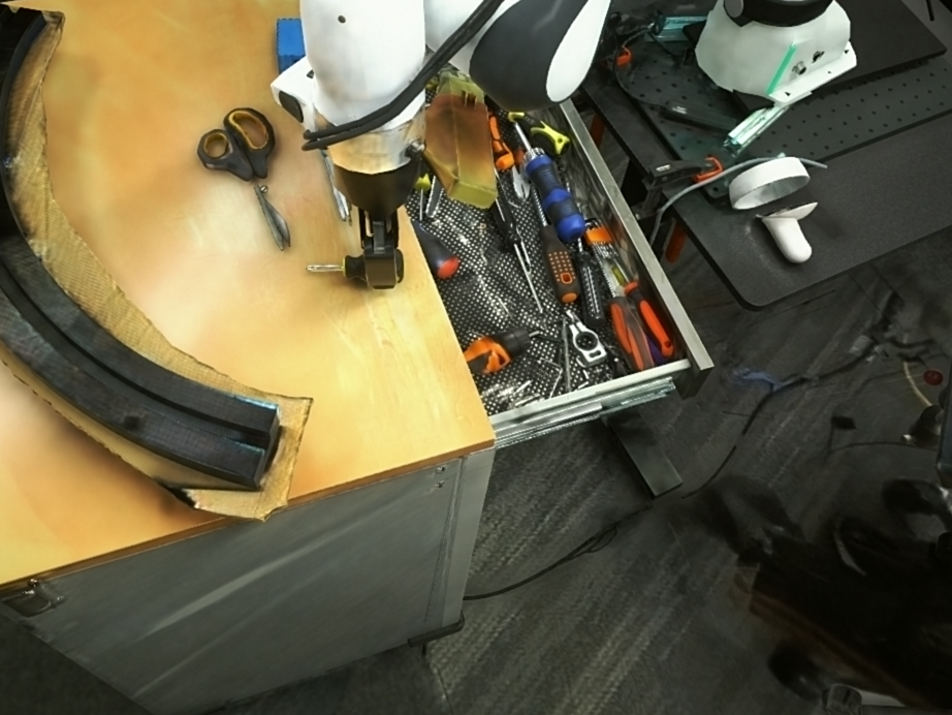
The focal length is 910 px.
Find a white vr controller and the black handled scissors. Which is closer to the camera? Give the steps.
White vr controller: at (763, 177), depth: about 107.2 cm
Black handled scissors: at (251, 152), depth: about 97.1 cm
Depths: 97.1 < 107.2
Answer: black handled scissors
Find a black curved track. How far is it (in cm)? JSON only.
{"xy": [212, 441], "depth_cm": 73.0}
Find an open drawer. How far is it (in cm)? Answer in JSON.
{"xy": [614, 395], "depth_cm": 97.2}
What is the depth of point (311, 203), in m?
0.96
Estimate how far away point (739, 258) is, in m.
1.11
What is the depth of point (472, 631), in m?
1.62
